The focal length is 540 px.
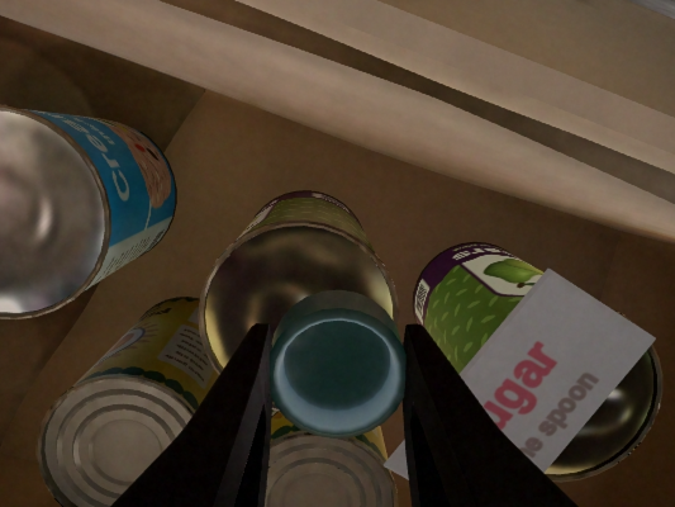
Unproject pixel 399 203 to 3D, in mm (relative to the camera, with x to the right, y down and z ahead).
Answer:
(29, -23, 249)

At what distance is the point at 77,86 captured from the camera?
21.5cm

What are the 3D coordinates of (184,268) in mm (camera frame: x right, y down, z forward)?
(-72, 7, 252)

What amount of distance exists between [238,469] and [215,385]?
1.4cm

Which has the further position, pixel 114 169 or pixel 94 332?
pixel 94 332

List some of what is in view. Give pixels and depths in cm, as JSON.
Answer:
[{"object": "short blue can", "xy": [57, 193], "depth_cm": 16.0}, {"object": "dark teal cylinder", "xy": [355, 379], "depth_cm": 11.2}]

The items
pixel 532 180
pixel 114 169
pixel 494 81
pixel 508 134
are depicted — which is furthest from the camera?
pixel 114 169

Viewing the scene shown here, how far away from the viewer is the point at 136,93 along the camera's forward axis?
225 mm

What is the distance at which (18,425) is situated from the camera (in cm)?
26.3

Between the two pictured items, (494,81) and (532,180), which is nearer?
(494,81)

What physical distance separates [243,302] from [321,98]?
0.07m

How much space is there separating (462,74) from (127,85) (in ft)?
0.68

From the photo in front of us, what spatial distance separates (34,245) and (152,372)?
53mm

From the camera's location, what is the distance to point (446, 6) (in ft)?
0.21

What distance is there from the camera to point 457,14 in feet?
0.21

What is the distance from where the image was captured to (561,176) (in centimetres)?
8.5

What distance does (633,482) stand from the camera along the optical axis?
0.21m

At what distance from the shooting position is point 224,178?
0.801 ft
